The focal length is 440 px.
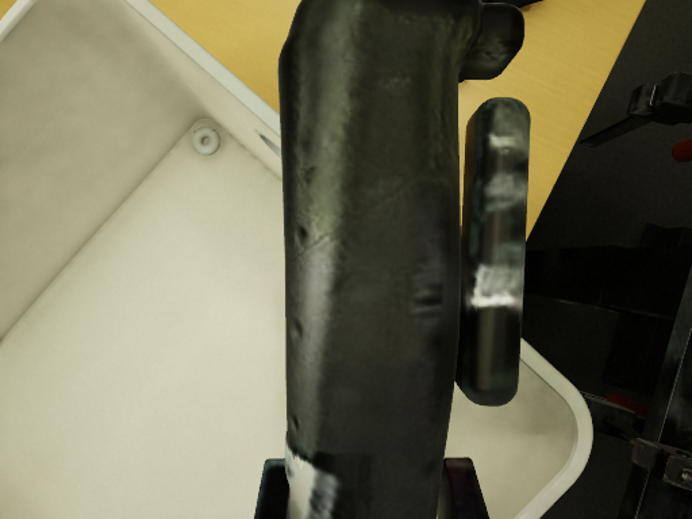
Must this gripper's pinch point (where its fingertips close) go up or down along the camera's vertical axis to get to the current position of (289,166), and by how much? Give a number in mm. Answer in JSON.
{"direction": "up", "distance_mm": 79}

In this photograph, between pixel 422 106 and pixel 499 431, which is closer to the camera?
pixel 422 106

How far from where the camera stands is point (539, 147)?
33.1 cm

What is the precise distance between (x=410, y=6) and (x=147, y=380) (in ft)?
1.031

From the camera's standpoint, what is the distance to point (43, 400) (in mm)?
331

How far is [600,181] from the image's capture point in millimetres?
1055

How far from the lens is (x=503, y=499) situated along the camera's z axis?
0.185 metres

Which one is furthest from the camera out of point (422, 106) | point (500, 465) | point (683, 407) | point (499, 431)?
point (683, 407)

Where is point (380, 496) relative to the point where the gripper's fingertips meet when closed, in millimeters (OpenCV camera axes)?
(2, -6, -22)

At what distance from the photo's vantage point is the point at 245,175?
33.4 centimetres

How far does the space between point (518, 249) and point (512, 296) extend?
11 mm

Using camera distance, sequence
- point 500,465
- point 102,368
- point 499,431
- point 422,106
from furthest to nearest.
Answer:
1. point 102,368
2. point 499,431
3. point 500,465
4. point 422,106

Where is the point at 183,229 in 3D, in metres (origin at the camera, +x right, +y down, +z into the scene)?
(-0.121, -0.023, 0.330)

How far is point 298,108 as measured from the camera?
3.90 inches

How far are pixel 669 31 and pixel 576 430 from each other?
1.263m

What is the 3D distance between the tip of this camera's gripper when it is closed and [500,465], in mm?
113

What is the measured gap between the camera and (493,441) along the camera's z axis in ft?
0.729

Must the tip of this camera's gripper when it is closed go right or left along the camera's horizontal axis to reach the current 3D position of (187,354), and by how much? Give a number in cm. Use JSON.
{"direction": "left", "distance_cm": 12.2}

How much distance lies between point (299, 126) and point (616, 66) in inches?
48.52

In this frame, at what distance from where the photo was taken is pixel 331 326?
96 mm

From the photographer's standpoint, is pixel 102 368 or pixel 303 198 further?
pixel 102 368

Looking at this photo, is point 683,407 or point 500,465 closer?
point 500,465

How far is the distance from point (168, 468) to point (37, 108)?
9.89 inches

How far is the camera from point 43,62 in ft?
0.669

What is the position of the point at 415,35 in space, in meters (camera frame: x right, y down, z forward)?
(0.015, -0.048, 0.095)

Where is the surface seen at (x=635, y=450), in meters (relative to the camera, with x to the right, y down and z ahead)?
(0.177, 0.116, 0.270)

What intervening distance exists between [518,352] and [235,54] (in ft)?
1.044
